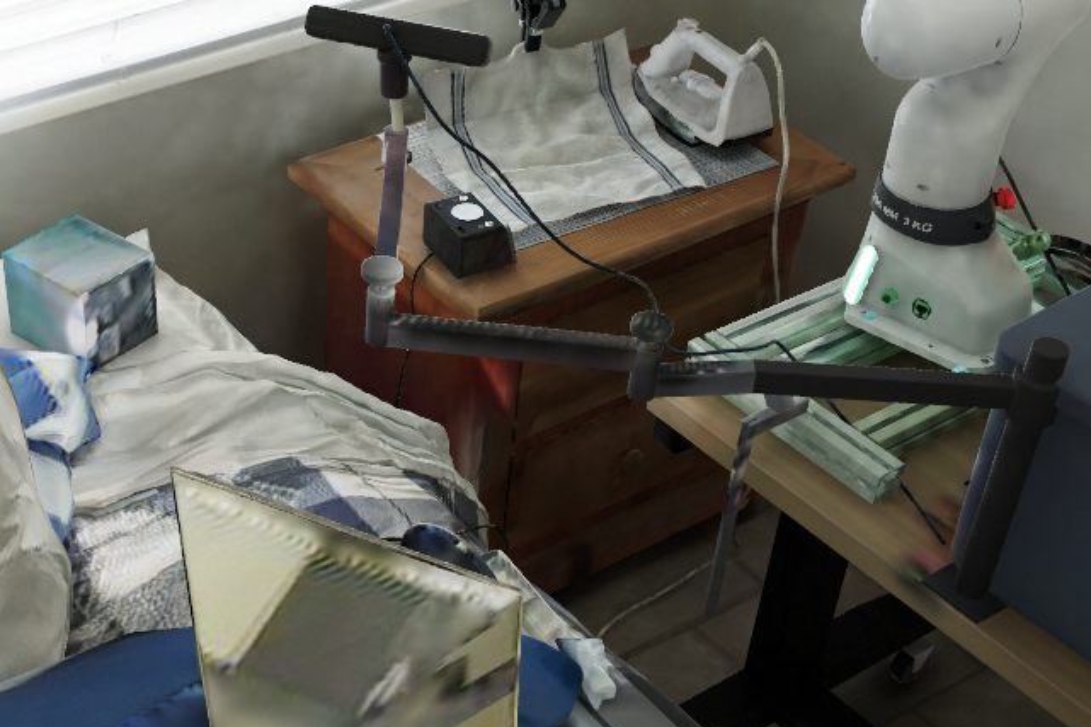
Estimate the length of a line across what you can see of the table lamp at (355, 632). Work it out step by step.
Actual size ≈ 24.8 cm
Opposite edges: (195, 646), (522, 619)
Apparent size = √((522 − 195)² + (646 − 619)²) = 328 px
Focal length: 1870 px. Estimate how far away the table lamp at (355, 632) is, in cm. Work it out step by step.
Depth = focal length × actual size ÷ apparent size = 1870 × 24.8 ÷ 328 = 141.4 cm
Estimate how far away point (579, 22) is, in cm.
280.6
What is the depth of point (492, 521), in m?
2.609
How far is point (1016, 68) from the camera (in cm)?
184.7
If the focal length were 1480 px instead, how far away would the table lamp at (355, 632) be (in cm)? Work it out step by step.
Depth = focal length × actual size ÷ apparent size = 1480 × 24.8 ÷ 328 = 111.9 cm
